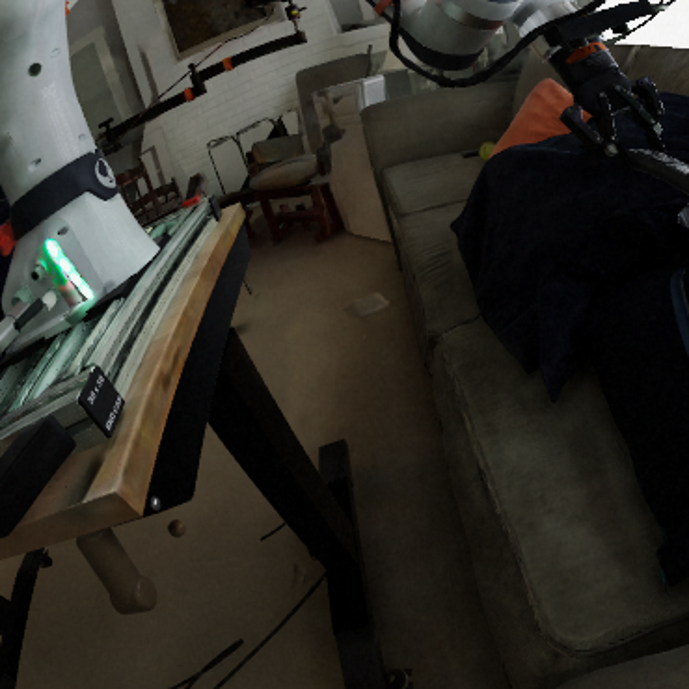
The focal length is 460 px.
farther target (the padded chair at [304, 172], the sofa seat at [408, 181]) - The padded chair
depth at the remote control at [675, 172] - 38.0 cm
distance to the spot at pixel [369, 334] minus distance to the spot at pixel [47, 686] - 75.7 cm
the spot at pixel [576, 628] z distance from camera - 27.5 cm
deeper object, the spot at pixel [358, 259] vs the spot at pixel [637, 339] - The spot at pixel [358, 259]
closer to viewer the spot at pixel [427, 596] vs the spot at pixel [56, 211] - The spot at pixel [56, 211]
